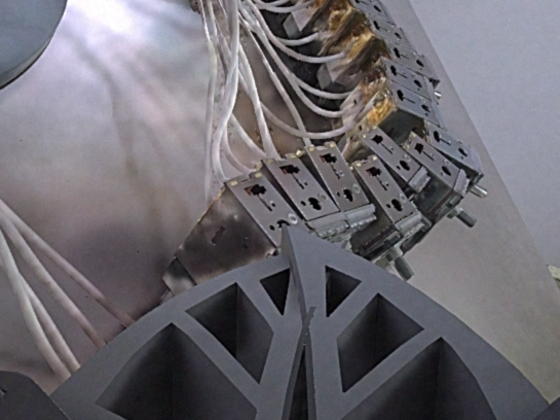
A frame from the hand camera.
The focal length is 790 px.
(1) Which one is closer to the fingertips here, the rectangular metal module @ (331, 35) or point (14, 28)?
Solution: point (14, 28)
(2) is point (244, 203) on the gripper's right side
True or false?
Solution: False.
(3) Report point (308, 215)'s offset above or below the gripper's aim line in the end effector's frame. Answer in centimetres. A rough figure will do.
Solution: 7 down
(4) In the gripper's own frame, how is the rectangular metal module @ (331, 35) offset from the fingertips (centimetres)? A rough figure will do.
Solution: 1 to the right; 4 down; 39 forward
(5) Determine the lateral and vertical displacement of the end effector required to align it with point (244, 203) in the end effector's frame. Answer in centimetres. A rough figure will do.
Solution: 3 to the left; 6 down
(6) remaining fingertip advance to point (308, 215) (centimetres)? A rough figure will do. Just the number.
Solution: 17
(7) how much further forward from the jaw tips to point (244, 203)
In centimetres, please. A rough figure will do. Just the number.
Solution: 16
